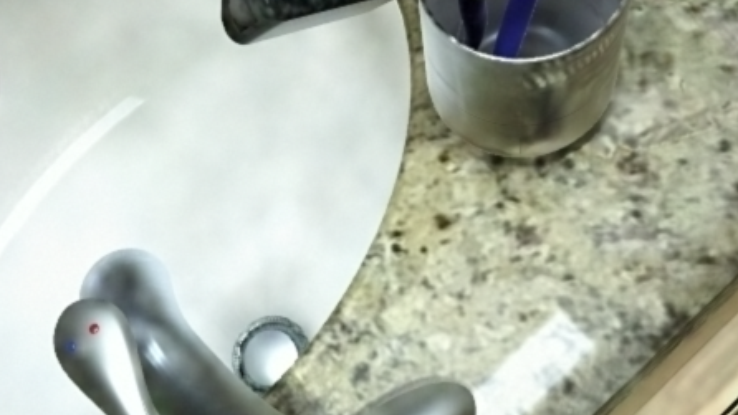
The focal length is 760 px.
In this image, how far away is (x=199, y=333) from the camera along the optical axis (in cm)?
54.1

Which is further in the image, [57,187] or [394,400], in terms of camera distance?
[57,187]

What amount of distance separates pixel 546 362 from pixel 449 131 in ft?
0.40

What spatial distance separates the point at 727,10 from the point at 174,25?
368 millimetres

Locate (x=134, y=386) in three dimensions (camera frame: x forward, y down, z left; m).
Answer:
(0.250, 0.058, 0.077)

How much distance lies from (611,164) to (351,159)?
0.706ft

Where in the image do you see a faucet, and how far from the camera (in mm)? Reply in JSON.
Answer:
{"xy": [90, 341], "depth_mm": 254}

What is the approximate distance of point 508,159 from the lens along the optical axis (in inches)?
14.75

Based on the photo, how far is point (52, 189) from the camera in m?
0.56

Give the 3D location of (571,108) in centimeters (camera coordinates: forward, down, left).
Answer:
(31.2, -4.1, -8.2)

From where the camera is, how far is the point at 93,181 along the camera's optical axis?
566 millimetres

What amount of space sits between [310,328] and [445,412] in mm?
208

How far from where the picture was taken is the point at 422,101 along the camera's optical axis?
15.37 inches

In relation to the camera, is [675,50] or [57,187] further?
[57,187]

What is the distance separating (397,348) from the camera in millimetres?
359

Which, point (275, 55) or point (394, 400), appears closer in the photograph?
point (394, 400)

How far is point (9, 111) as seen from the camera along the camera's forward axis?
1.803ft

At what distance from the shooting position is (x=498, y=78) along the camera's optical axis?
0.28 metres
